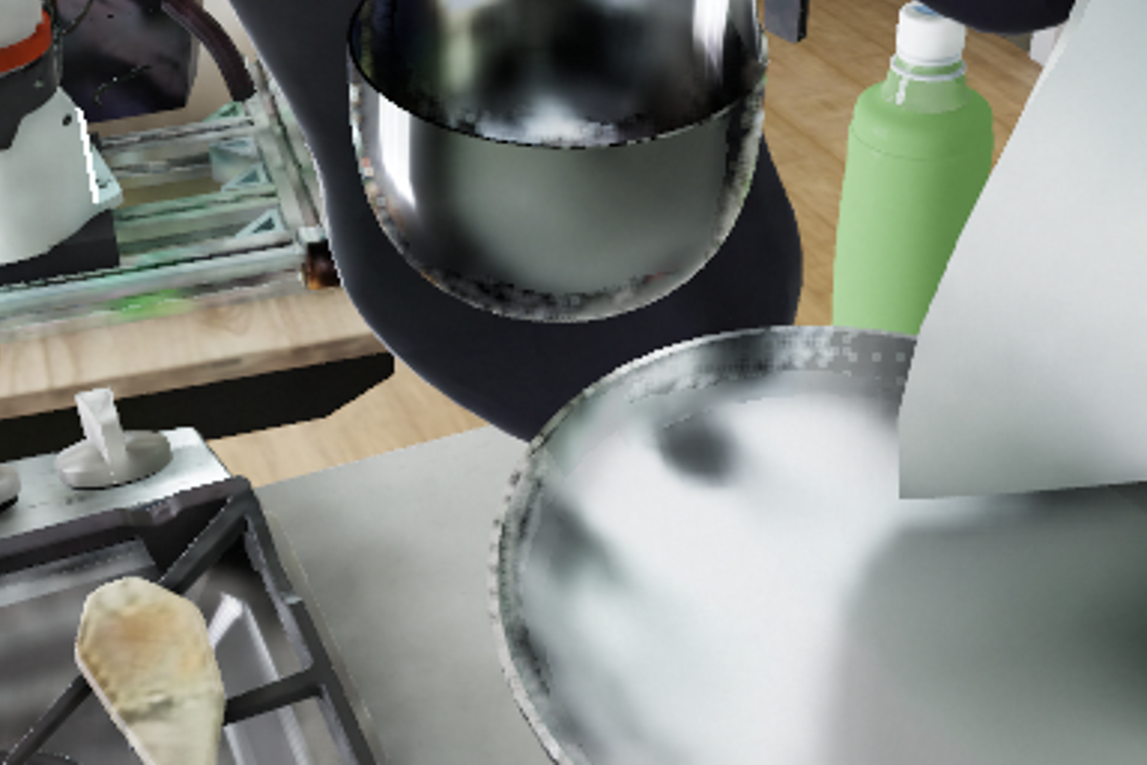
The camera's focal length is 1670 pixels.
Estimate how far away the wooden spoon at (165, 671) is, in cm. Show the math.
Physical size ≈ 4.6 cm
Opposite edges: (95, 693), (214, 657)
Size in pixels = √((214 − 95)² + (693 − 657)²) = 124 px
Depth = focal length × physical size ÷ size in pixels = 1670 × 4.6 ÷ 124 = 62.0 cm
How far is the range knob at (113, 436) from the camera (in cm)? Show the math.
Physical size ≈ 3.7 cm
Opposite edges: (113, 406), (113, 487)
Size in pixels = 487 − 406 = 81 px
Depth = focal length × physical size ÷ size in pixels = 1670 × 3.7 ÷ 81 = 76.3 cm
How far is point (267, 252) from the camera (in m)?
1.26
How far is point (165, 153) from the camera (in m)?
1.42
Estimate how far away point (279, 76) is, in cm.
34.0
